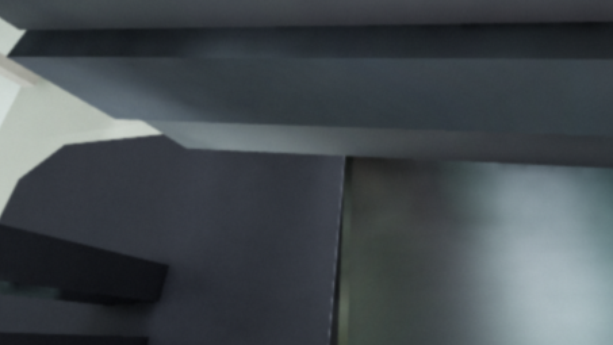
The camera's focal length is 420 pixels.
| depth to the surface at (x=223, y=130) | 16cm |
| the surface at (x=453, y=42) camera depth | 8cm |
| depth reading for the surface at (x=428, y=318) | 12cm |
| lens-to-surface at (x=443, y=341) distance | 12cm |
| more distant: the surface at (x=269, y=196) or the surface at (x=172, y=64) | The surface at (x=269, y=196) |
| point-to-point distance the surface at (x=453, y=42)–the surface at (x=223, y=130) | 10cm |
| measured depth of the surface at (x=540, y=171) | 12cm |
